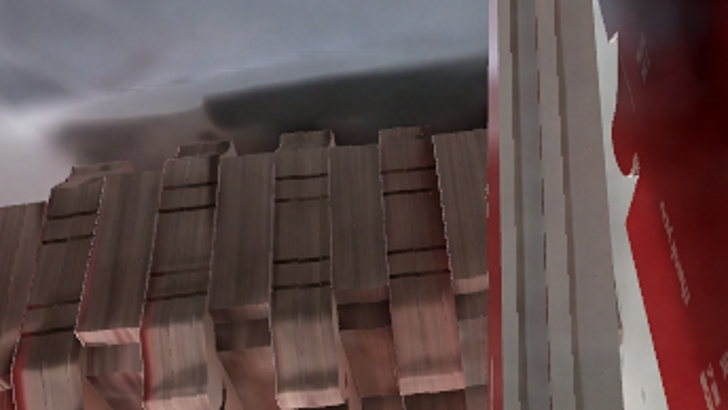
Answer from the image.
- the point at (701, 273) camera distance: 0.27 metres
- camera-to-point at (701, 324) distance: 0.28 metres
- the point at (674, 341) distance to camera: 0.31 metres
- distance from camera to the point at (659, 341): 0.33 metres
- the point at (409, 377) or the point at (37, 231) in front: the point at (409, 377)
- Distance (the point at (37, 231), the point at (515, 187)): 0.59 metres
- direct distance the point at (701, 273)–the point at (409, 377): 0.32 metres
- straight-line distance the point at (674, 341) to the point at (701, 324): 0.04 metres
